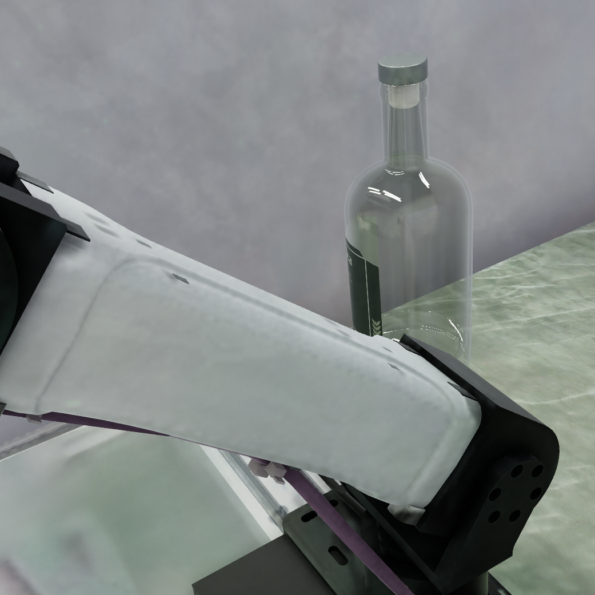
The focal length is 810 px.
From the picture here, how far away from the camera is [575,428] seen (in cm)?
54.7

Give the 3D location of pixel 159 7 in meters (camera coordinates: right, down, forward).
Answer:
(-0.089, -0.188, 0.528)

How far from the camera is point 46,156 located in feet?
1.757

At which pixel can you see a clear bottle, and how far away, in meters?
(402,242), 0.531 meters

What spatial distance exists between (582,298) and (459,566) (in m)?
0.394

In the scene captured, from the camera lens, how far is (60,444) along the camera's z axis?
23.27 inches

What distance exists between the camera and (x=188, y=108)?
1.864 ft

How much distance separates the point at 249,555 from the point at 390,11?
409 millimetres

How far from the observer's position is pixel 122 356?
0.234 meters

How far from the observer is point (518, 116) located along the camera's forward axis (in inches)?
28.81

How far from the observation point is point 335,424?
0.965ft

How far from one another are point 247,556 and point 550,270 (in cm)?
40.4

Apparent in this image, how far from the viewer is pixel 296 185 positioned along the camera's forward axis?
25.22 inches

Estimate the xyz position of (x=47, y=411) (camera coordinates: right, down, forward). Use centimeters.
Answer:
(-7.2, 3.3, 23.4)

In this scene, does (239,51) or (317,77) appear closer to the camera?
(239,51)

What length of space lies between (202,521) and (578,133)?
0.526m

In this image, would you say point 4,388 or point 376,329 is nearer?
point 4,388
